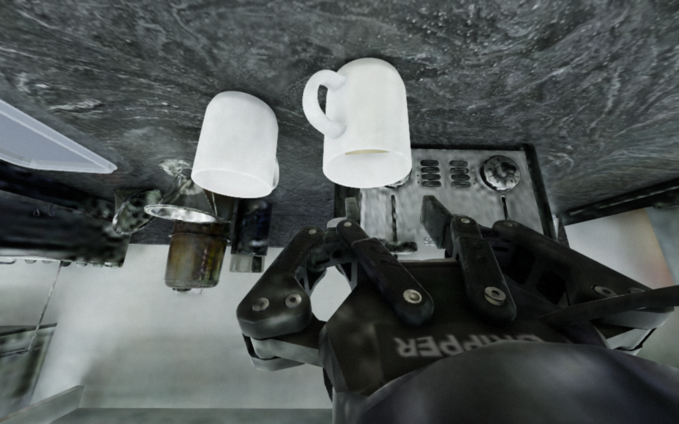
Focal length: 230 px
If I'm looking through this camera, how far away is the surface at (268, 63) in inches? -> 7.9 inches
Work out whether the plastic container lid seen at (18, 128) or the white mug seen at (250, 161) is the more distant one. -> the plastic container lid
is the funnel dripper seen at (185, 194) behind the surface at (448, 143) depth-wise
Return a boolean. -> true
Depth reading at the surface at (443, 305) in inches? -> 2.9 inches
